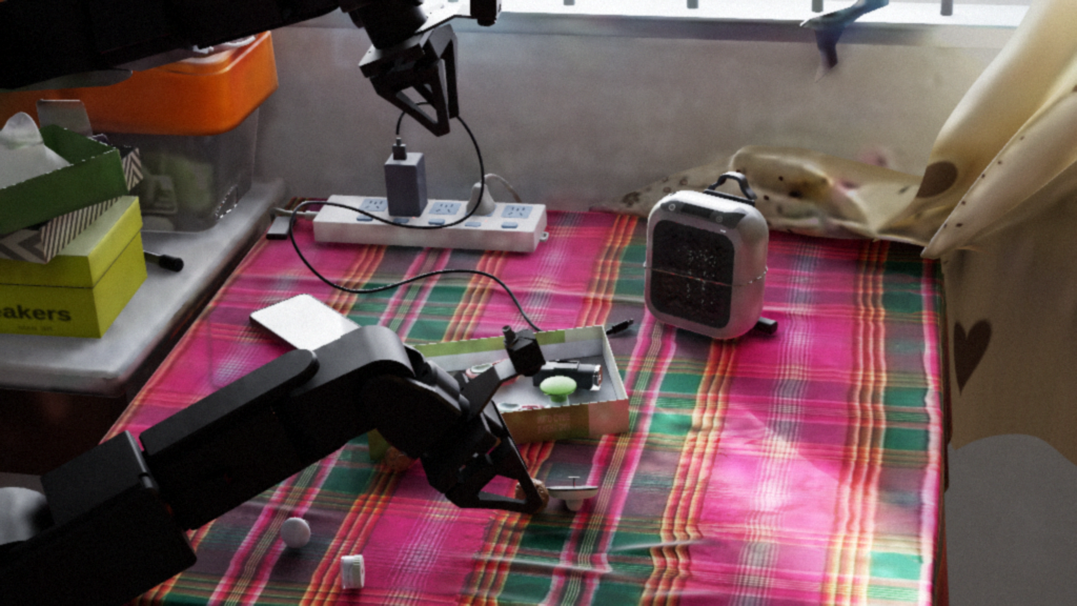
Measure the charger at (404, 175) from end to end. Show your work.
Real size ≈ 8.6 cm
Edges: (402, 144), (408, 216)
Size in the image = √((408 − 402)² + (216 − 144)²) = 72 px
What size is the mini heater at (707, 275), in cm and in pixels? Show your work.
Real size ≈ 14.9 cm
Edges: (699, 192), (713, 337)
Size in the image = √((713 − 699)² + (337 − 192)²) = 146 px
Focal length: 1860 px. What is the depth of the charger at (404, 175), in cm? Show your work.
Depth = focal length × real size ÷ size in the image = 1860 × 8.6 ÷ 72 = 222.2 cm
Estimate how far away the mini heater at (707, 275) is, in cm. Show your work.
Depth = focal length × real size ÷ size in the image = 1860 × 14.9 ÷ 146 = 189.8 cm
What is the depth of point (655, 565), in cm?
158.9
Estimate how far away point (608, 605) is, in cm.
154.3
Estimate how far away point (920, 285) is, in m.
2.02
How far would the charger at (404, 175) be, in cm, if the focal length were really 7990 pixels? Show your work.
Depth = focal length × real size ÷ size in the image = 7990 × 8.6 ÷ 72 = 954.4 cm
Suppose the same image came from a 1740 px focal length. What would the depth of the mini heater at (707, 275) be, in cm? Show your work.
Depth = focal length × real size ÷ size in the image = 1740 × 14.9 ÷ 146 = 177.6 cm
